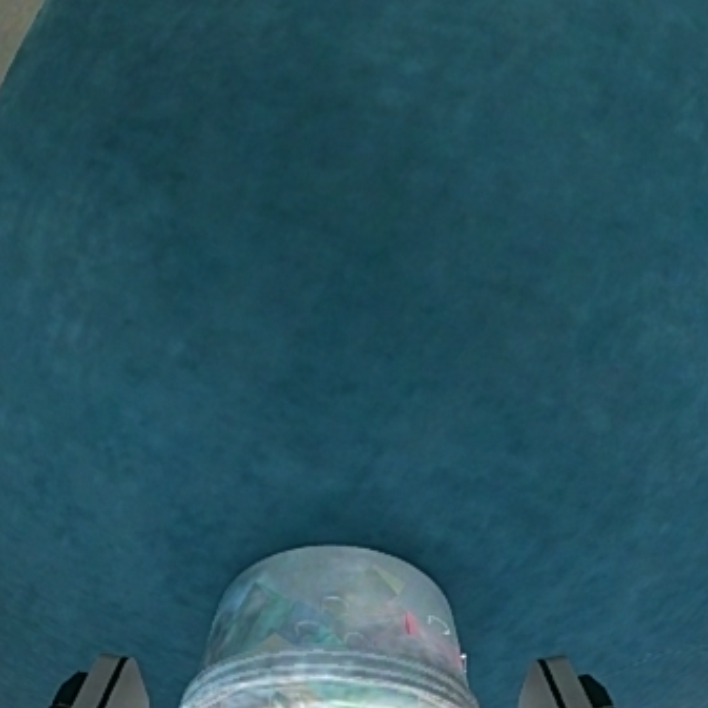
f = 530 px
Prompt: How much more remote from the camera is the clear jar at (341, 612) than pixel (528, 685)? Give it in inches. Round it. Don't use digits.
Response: two inches

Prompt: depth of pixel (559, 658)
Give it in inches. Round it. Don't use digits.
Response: four inches

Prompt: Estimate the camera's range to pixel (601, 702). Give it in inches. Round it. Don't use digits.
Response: three inches

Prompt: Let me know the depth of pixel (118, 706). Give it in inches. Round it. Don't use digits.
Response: three inches

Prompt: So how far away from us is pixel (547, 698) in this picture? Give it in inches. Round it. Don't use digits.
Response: three inches

